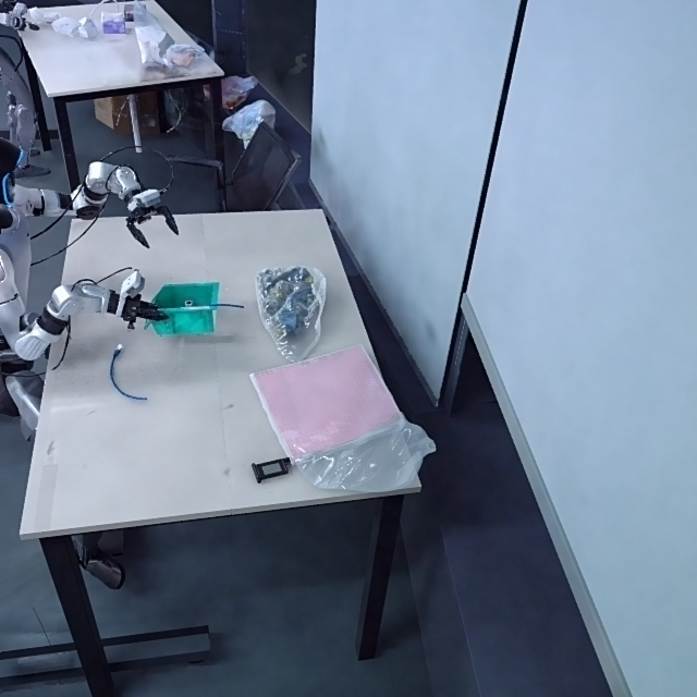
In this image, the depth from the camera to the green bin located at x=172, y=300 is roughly 1.82 metres.
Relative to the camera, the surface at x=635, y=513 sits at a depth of 1.02 metres.
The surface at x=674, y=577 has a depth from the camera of 0.93 metres.
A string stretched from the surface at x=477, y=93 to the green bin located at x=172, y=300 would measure 0.88 metres.
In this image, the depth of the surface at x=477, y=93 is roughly 1.65 metres.
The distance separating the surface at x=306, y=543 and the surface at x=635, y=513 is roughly 1.46 metres.
